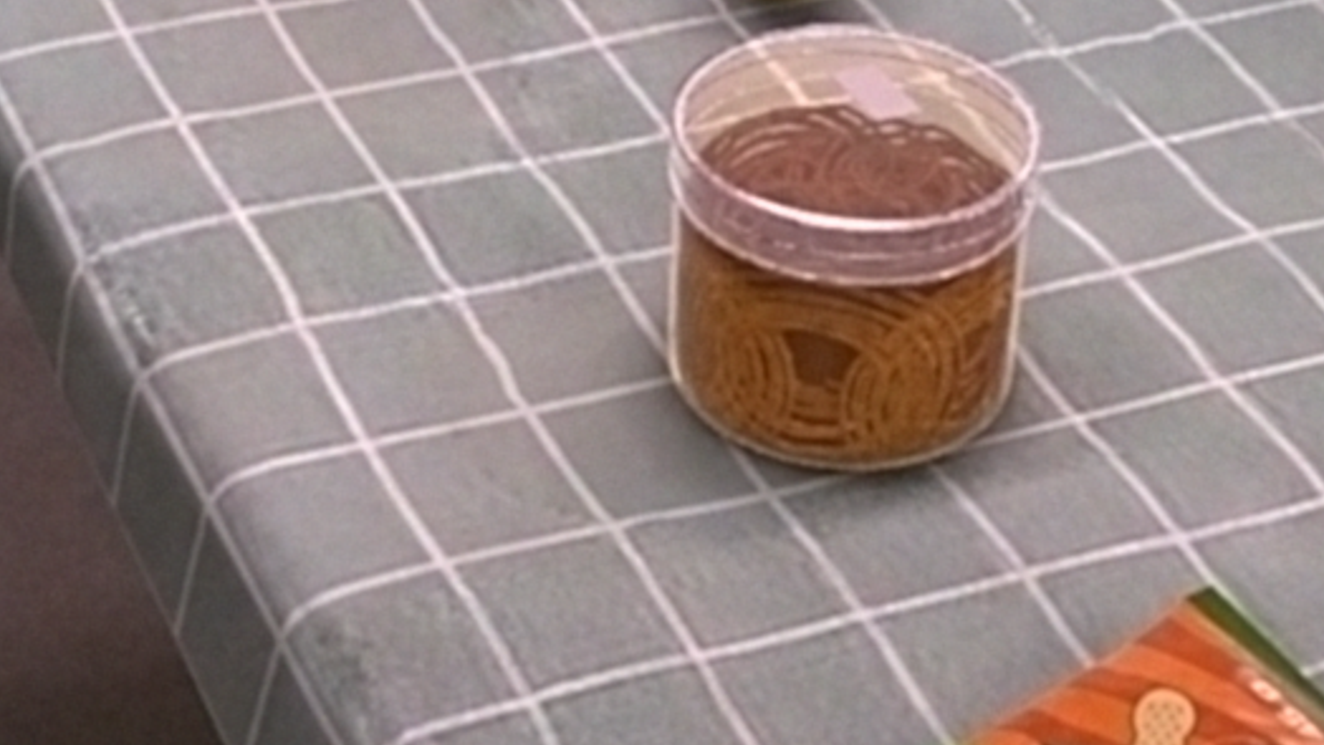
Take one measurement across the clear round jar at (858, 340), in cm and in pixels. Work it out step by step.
Actual size ≈ 7.9 cm
Opposite edges: (670, 325), (1013, 354)
Apparent size = √((1013 − 670)² + (354 − 325)²) = 344 px
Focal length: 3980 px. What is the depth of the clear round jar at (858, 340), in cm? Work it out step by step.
Distance from the camera = focal length × actual size / apparent size = 3980 × 7.9 / 344 = 91.4 cm
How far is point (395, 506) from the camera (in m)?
0.89
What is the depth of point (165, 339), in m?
0.95
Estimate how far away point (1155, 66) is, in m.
1.06
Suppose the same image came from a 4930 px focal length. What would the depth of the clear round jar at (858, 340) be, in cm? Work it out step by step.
Distance from the camera = focal length × actual size / apparent size = 4930 × 7.9 / 344 = 113.2 cm
